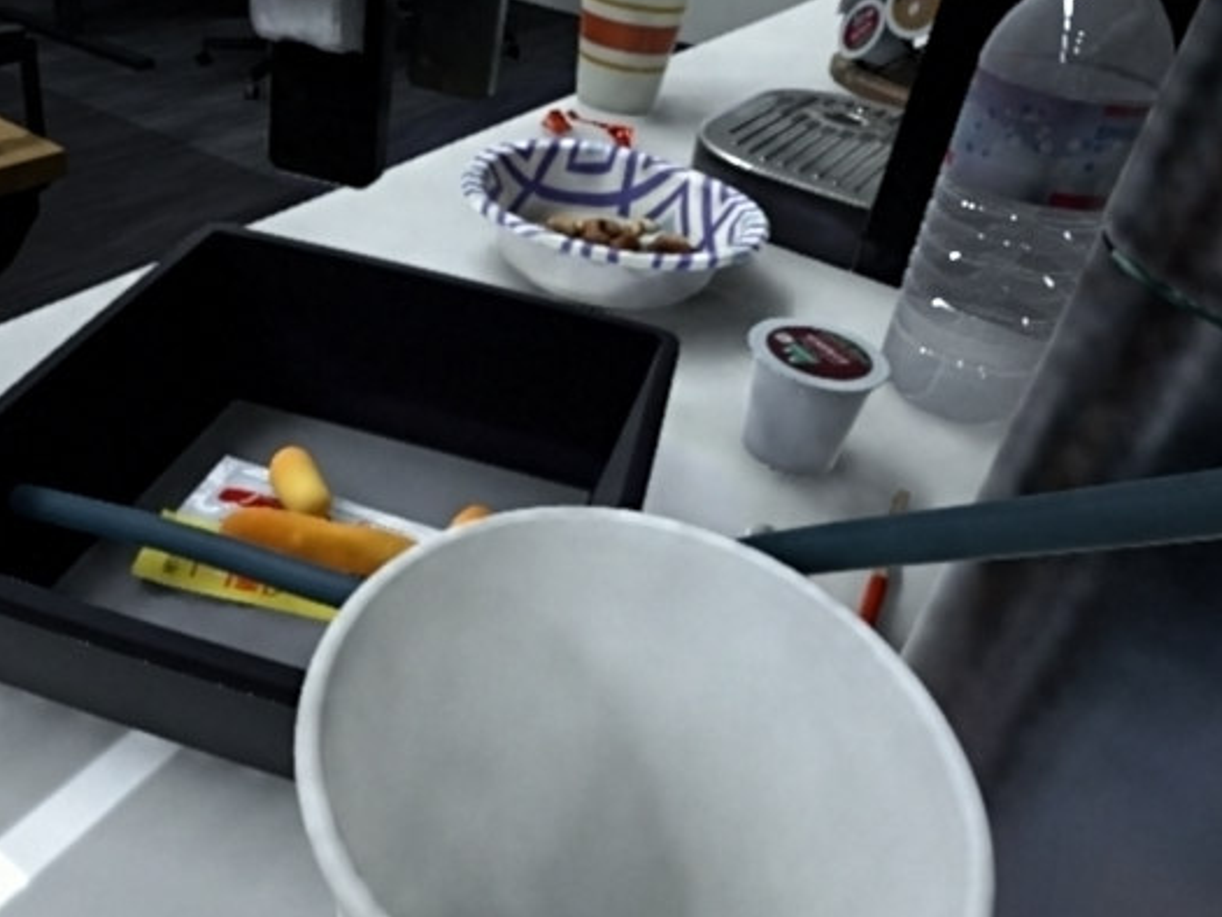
Query: What gripper opening do I need for the small white pod at (x=799, y=359)? Use m. Digits only.
Result: 0.041
Query: Need the closer of the small white pod at (x=799, y=359) and the patterned bowl at (x=629, y=178) to the camera.
Result: small white pod
Query: Estimate the actual length of the small white pod at (x=799, y=359). Use m. Digits only.
Result: 0.058
